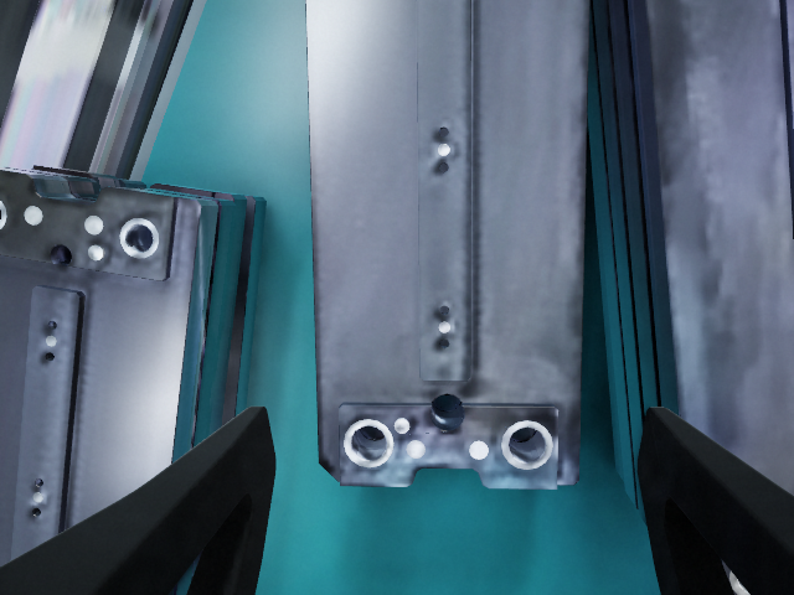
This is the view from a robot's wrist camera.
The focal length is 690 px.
Operator: If the gripper were to line up with pixel <30, 507>, would it shift left or right?
Robot: left
Operator: How far away does pixel <632, 408> sit from the point where this was shot? (Unit: cm) Just the number.
Robot: 15.6
Operator: Please say distance from gripper finger tip until pixel <66, 310>. (Unit: cm) Just the number.
Robot: 8.2
Operator: How far must the arm move sideways so the gripper is aligned with pixel <632, 408>? (Unit: cm)
Robot: 4.2 right
